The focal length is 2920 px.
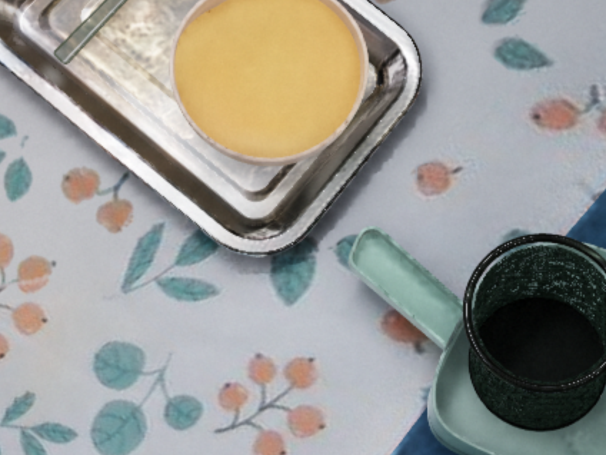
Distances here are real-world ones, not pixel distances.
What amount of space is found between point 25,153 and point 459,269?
0.273 meters

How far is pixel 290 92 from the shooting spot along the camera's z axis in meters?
1.747

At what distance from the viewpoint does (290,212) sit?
175.8 cm

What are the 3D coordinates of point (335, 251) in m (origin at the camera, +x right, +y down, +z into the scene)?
(0.019, 0.014, 1.764)

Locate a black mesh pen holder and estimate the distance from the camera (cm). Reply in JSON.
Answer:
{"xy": [529, 358], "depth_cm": 173.9}

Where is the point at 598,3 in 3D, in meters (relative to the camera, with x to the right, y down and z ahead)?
(0.184, -0.139, 1.819)

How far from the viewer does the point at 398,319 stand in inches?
68.93

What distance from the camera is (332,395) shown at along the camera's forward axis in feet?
5.693

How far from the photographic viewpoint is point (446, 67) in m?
1.803

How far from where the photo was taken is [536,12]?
181.6cm

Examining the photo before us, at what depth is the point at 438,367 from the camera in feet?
5.578

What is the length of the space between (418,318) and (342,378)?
6.5cm

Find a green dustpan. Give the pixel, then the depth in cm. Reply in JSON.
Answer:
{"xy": [453, 411], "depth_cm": 173.2}

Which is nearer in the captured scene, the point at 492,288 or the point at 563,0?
the point at 492,288

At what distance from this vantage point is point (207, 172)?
177.6cm

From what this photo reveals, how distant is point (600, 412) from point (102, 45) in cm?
37.9

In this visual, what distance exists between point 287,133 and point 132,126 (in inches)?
4.15
